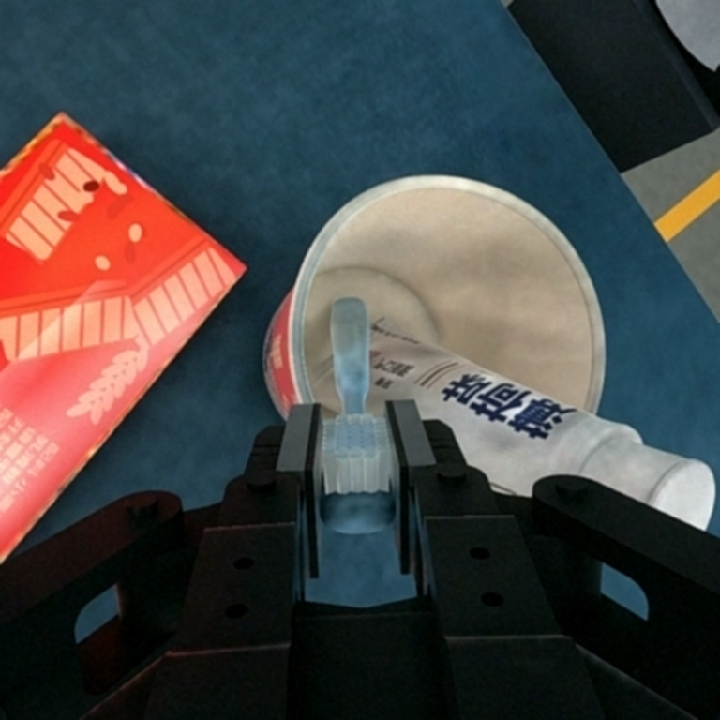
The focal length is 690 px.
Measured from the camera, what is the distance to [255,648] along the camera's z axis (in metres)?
0.067

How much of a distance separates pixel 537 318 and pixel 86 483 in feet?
0.645

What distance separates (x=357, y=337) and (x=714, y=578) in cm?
16.0

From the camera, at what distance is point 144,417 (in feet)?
0.980

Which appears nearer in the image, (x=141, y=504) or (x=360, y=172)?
(x=141, y=504)

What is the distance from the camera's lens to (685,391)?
39.6cm

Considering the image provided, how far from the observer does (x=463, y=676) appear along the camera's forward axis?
6.2cm

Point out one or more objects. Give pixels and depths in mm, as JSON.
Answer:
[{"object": "toothbrush", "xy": [358, 485], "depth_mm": 132}]

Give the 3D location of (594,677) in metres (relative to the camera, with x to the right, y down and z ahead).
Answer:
(0.025, 0.033, 0.072)

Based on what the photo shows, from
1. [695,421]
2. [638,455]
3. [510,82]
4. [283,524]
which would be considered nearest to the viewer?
[283,524]

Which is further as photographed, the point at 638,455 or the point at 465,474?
the point at 638,455

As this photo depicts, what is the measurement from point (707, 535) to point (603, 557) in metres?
0.014

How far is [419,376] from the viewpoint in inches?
10.14

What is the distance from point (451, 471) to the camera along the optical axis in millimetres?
114

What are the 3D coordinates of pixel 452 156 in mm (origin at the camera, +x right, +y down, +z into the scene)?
(47, -105, 355)

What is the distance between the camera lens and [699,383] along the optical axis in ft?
1.312

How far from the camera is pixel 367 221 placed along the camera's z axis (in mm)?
246
